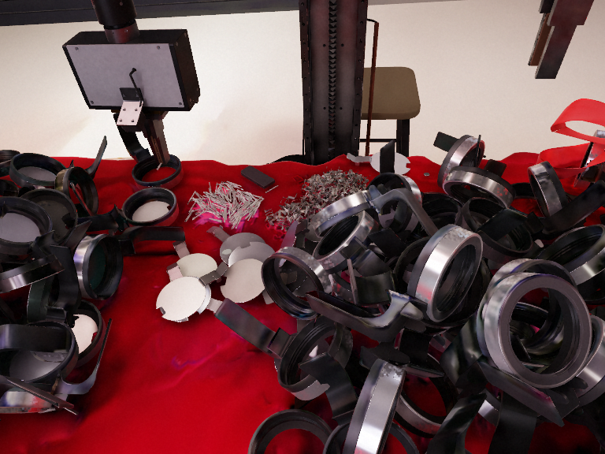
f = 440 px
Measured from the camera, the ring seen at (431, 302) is 12.3 in away.
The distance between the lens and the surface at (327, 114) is 43.6 in.
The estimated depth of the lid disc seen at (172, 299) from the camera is 18.3 in.
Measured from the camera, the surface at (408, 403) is 13.4 in away.
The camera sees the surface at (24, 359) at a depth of 15.8 in.
